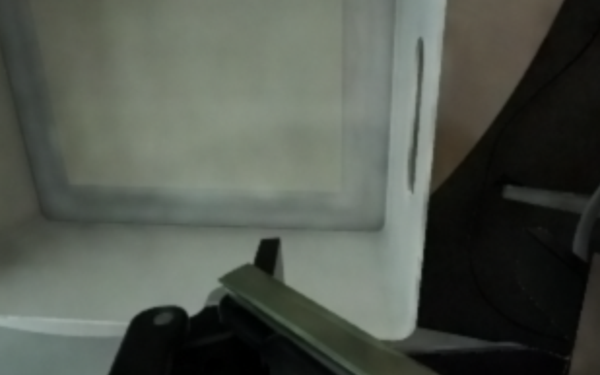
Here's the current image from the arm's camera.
point x=263, y=243/the white box at x=113, y=142 farther from lens = white box at x=113, y=142
est. distance the white box at x=113, y=142 to point x=257, y=204 (cm) = 15
dist point x=263, y=243 to point x=313, y=346 (cm) = 7
